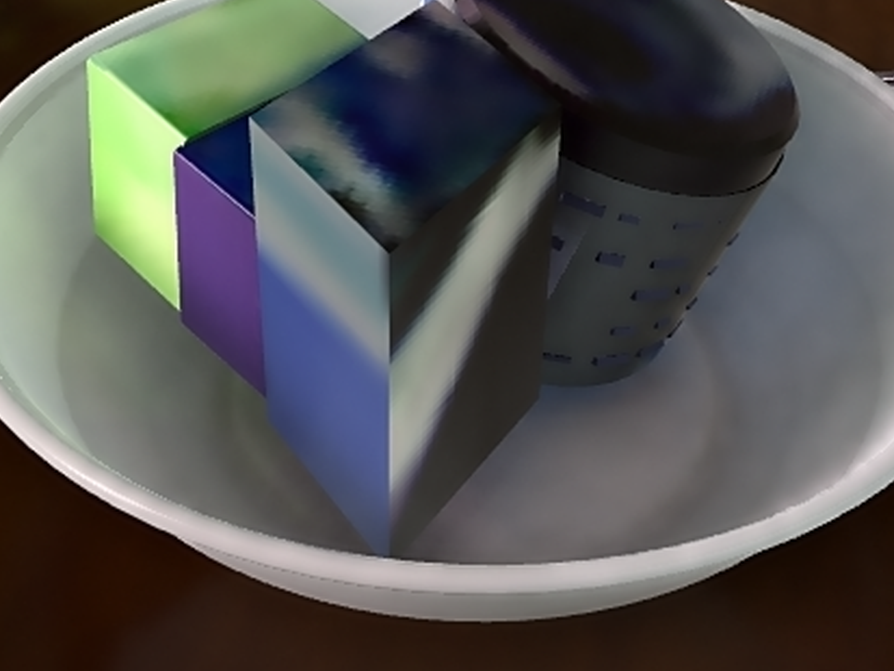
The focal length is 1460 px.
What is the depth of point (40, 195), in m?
0.20
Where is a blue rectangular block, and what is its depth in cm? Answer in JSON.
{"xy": [431, 241], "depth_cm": 14.5}
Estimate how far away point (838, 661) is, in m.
0.18
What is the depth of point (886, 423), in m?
0.18
